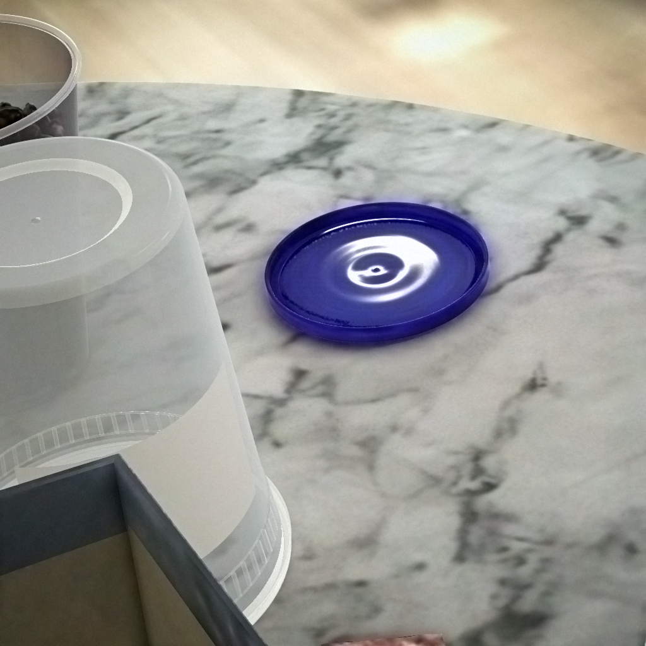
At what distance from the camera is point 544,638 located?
0.574 m

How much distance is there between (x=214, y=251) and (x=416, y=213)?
0.273ft

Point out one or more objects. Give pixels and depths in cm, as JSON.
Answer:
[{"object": "blue lid", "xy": [433, 274], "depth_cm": 72.9}]

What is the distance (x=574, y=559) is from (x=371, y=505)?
72 mm

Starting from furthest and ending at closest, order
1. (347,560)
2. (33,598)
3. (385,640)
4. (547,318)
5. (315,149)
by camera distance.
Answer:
(315,149) → (547,318) → (347,560) → (385,640) → (33,598)

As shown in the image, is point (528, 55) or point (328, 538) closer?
point (328, 538)

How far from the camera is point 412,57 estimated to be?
2450mm

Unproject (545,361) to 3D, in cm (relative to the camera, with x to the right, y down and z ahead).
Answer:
(8.1, 1.4, 68.4)

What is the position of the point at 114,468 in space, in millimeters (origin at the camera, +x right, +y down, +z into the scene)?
(-53, 37, 480)

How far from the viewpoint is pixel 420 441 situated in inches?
25.78

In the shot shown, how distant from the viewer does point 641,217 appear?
0.753m

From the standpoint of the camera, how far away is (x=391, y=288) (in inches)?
28.50

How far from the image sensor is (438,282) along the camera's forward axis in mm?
724

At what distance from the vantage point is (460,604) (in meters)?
0.589

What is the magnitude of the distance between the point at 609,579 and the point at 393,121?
0.994 ft

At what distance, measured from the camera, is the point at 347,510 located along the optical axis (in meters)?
0.630

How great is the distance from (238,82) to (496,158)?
5.486ft

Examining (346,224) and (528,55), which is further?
(528,55)
